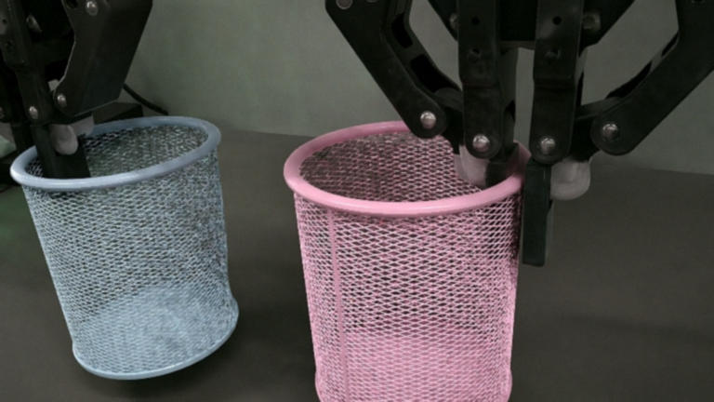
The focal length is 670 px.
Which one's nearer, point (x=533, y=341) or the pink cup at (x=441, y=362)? the pink cup at (x=441, y=362)
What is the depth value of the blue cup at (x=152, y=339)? 32.9 centimetres
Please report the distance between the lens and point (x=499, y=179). 22.2 centimetres
